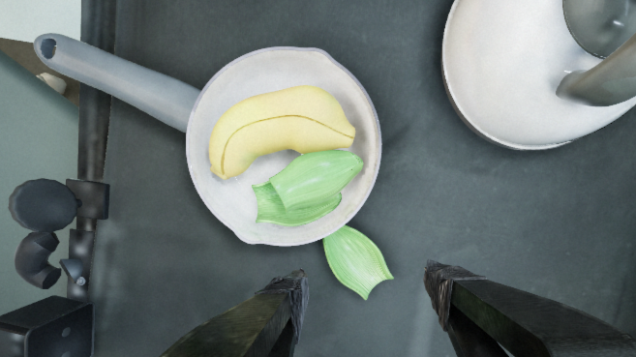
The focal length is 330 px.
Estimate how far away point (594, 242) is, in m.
0.241
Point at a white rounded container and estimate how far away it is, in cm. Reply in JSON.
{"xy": [525, 45], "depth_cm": 16.1}
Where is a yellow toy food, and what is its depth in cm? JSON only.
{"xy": [298, 125], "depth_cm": 18.3}
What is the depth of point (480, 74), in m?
0.181
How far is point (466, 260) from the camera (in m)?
0.239
